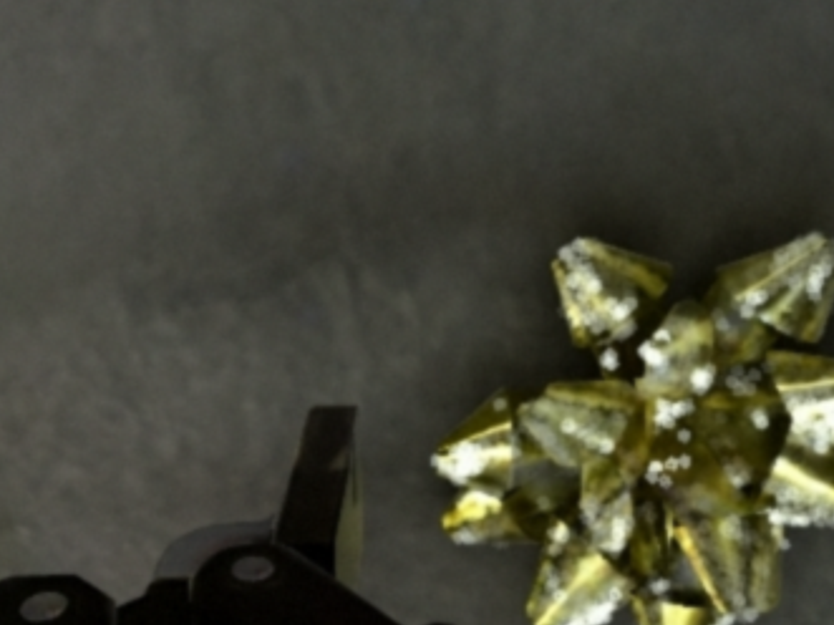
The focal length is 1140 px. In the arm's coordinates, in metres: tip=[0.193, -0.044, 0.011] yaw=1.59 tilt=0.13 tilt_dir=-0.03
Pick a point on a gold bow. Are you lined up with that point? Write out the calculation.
Gold bow: at (671, 407)
Going straight down, the gripper lands at: (658, 409)
Gap right in the image ≈ 0.002 m
Gap up in the image ≈ -0.002 m
Image right, in the arm's axes = (cos(yaw), sin(yaw)) = (cos(1.59), sin(1.59)) = (-0.019, 1.000)
Image up, in the arm's axes = (-sin(yaw), cos(yaw)) = (-1.000, -0.019)
Move = gap right · image right + gap up · image up = 0.002 · (-0.019, 1.000) + (-0.002) · (-1.000, -0.019) = (0.002, 0.002) m
New position = tip + move = (0.193, -0.044) + (0.002, 0.002) = (0.195, -0.042) m
Distance to move = √(0.002² + 0.002²) = 0.003 m
Lined up (within 0.02 m)? 0.003 < 0.02, so yes
